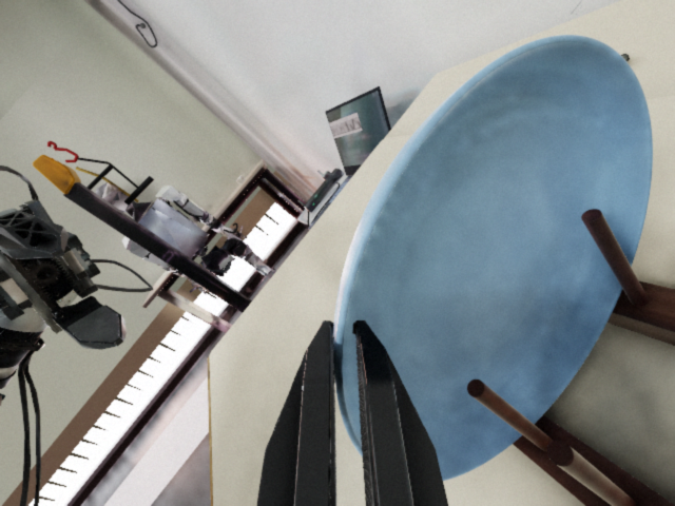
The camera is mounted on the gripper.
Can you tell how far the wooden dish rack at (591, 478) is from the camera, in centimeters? 11.6
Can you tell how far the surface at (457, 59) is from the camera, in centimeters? 66.2
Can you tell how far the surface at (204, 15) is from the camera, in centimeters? 140.2
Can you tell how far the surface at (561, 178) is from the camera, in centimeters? 16.6
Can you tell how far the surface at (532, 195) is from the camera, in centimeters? 15.8
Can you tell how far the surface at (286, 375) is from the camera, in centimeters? 43.2
